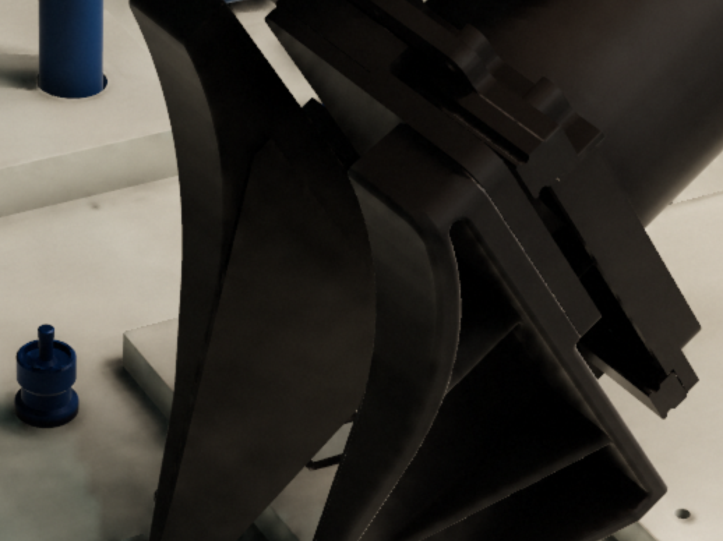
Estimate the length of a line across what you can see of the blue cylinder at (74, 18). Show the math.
Physical size ≈ 1.5 cm
Opposite edges: (39, 18), (103, 18)
Size in pixels = 103 − 39 = 64 px
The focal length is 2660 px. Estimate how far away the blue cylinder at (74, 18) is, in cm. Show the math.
Depth = focal length × physical size ÷ size in pixels = 2660 × 1.5 ÷ 64 = 62.3 cm
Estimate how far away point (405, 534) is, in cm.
47.4
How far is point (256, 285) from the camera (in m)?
0.488
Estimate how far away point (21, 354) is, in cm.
56.1
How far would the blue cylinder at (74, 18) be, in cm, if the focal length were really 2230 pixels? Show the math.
Depth = focal length × physical size ÷ size in pixels = 2230 × 1.5 ÷ 64 = 52.3 cm
